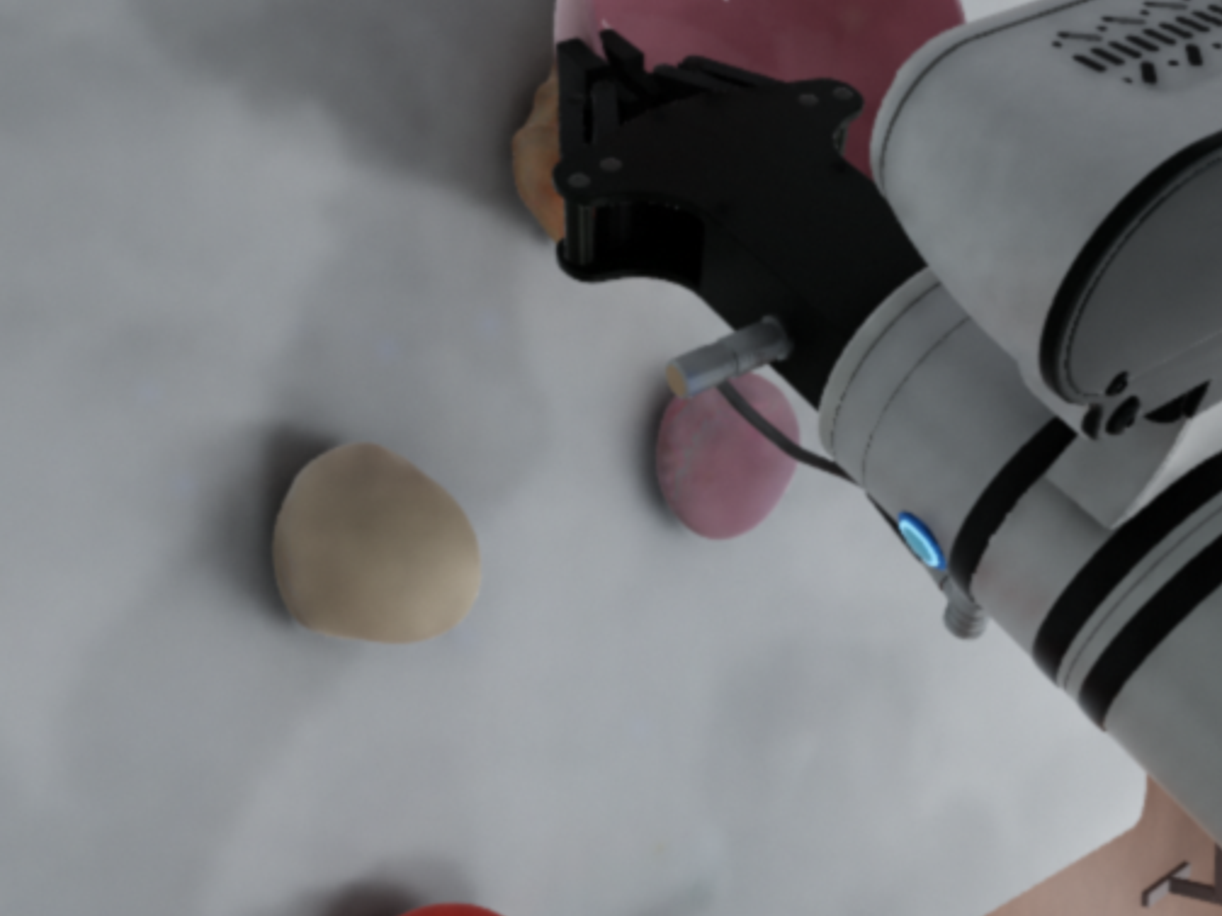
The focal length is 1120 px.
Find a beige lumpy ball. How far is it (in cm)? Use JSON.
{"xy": [375, 509], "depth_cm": 31.2}
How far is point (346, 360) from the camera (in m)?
0.355
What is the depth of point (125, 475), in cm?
30.6
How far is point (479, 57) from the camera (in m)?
0.390
